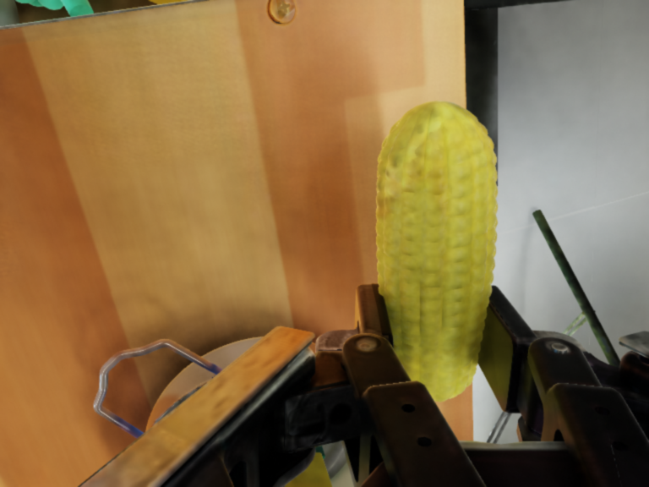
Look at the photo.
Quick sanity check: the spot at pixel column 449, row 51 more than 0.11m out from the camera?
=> Yes
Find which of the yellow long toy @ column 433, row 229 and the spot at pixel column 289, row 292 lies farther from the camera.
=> It would be the spot at pixel column 289, row 292.
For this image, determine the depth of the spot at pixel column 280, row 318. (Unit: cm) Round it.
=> That's 20cm.
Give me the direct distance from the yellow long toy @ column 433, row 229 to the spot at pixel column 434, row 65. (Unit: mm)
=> I'd say 76mm.
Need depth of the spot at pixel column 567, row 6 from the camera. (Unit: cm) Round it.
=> I'd estimate 79cm.
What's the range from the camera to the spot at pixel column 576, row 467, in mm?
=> Around 85mm.
